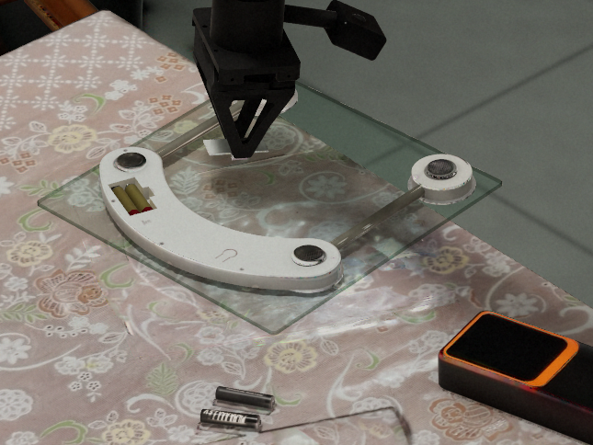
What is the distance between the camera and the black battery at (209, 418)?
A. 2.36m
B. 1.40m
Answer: A
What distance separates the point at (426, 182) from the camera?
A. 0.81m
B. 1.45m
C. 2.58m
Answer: C
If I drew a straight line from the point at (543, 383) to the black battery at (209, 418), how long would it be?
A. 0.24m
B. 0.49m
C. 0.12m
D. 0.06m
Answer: A
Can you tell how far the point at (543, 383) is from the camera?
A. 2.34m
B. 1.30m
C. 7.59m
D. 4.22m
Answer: A
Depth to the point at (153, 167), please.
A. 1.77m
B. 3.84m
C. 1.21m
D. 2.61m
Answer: D
